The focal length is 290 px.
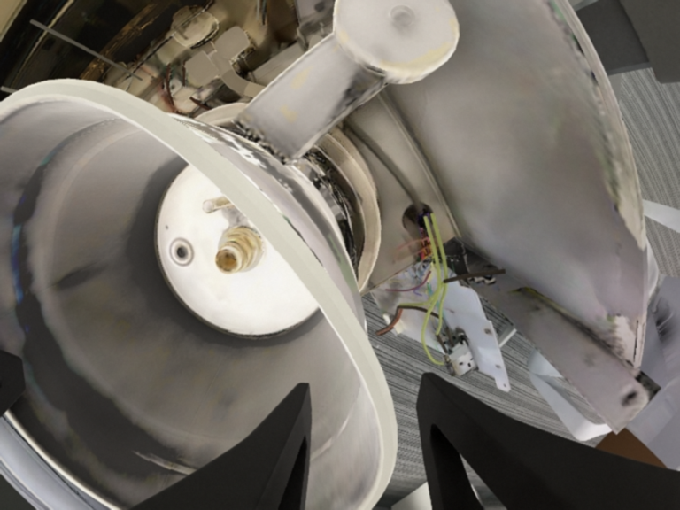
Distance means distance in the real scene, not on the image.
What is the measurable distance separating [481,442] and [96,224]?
0.603 feet

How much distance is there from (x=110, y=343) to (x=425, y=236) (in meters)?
0.257

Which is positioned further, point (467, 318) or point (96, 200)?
point (467, 318)

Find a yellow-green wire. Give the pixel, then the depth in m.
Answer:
[438, 286], 0.227 m

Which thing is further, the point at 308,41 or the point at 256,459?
the point at 308,41

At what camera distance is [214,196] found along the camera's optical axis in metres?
0.192

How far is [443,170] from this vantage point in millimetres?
203

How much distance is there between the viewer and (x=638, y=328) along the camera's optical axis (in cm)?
6.5

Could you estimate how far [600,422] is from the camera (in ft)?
1.423

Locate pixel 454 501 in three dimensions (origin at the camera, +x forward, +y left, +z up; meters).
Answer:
(0.047, -0.027, -0.057)

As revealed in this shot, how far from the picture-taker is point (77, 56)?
0.099 m

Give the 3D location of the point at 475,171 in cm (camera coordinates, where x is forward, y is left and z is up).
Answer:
(15.3, -7.8, 4.9)

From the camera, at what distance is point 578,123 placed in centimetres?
6.0

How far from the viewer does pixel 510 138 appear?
0.101 metres

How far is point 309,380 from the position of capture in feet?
0.462

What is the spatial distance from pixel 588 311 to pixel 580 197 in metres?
0.062

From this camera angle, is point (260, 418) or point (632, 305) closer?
point (632, 305)

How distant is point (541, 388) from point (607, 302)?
724 millimetres
